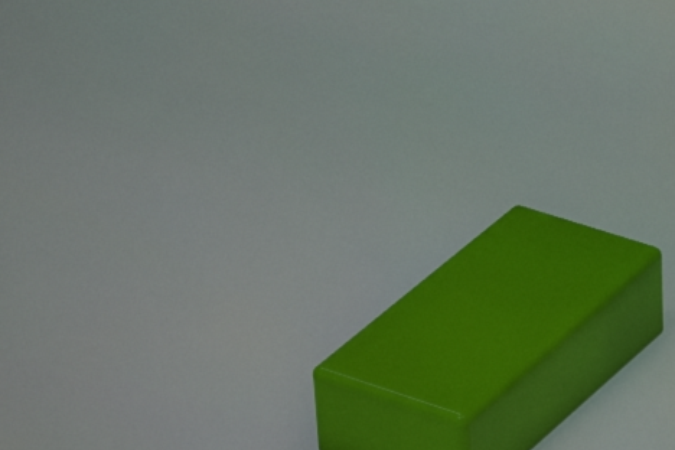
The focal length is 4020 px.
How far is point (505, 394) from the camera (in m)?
0.612
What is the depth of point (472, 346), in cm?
62.0
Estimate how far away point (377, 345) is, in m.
0.622
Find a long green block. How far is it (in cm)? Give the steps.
Position in the image: (527, 316)
Endpoints: (424, 278), (557, 426)
Size in pixels = sqrt((557 - 424)^2 + (426 - 278)^2) = 199 px
Physical size: about 3.3 cm
Distance from the camera = focal length * physical size / size in pixels = 4020 * 3.3 / 199 = 66.7 cm
